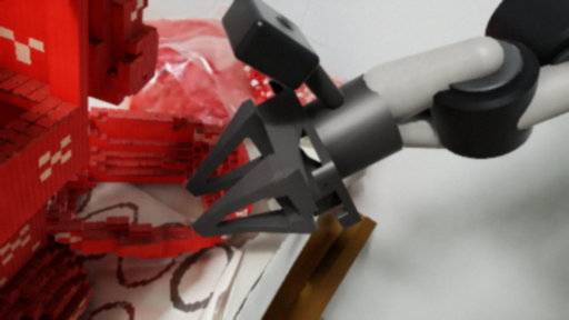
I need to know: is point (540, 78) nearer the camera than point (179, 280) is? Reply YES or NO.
YES
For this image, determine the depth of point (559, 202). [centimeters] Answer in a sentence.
I'd estimate 70 centimeters.
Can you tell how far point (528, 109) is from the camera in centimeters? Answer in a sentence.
It's 22 centimeters away.
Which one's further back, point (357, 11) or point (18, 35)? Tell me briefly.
Farther: point (357, 11)
